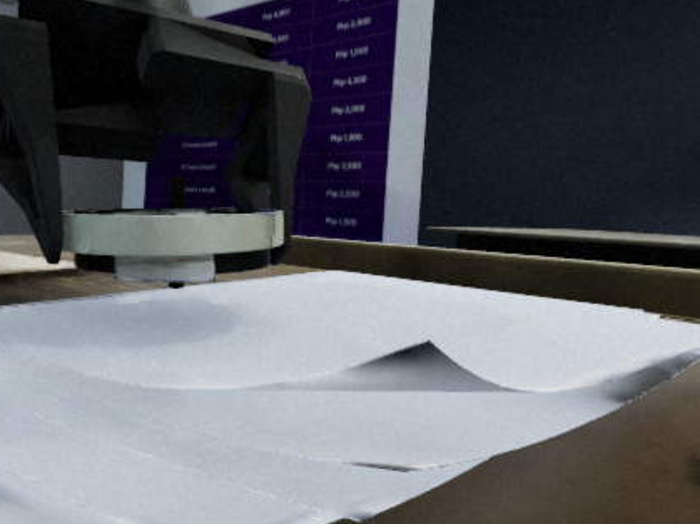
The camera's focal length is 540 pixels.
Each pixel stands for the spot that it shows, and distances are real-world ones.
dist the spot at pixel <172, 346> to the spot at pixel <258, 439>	0.09 m
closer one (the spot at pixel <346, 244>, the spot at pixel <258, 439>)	the spot at pixel <258, 439>
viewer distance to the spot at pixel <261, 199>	0.25 m
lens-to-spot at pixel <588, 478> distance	0.12 m
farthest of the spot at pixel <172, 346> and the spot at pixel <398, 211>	the spot at pixel <398, 211>
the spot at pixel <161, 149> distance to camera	1.21 m
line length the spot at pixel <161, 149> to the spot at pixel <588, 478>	1.23 m
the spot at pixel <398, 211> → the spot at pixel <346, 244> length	0.36 m
